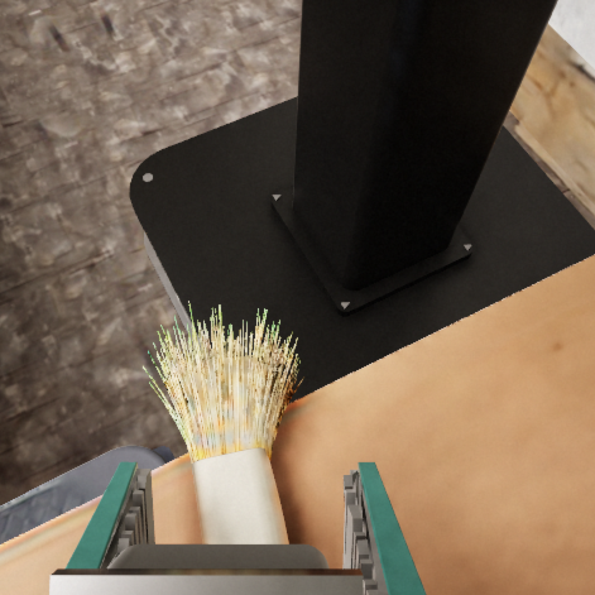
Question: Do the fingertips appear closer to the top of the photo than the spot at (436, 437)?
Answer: No.

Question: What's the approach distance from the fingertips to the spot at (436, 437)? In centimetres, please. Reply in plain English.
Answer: Counting only the direction the gripper points, the spot at (436, 437) is ahead of the jaw tips by 3.2 centimeters.

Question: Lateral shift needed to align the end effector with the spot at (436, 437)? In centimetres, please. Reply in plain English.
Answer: Seen from the wrist camera, the spot at (436, 437) is offset from the fingertips by 5.2 centimeters right.

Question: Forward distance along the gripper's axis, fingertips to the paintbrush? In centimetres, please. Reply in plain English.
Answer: Only counting the approach direction, the paintbrush is forward of the fingertip plane by 2.8 centimeters.

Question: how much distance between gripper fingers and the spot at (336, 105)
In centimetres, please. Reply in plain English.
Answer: The distance separating the spot at (336, 105) from the fingertips is 44.8 centimeters.

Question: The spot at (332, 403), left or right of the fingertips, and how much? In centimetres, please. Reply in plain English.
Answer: Measured sideways from the fingers, the position of the spot at (332, 403) is 2.3 centimeters right.

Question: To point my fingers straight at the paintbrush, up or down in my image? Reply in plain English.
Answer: For the fingers to point right at the paintbrush, the wrist-cam view says move up.

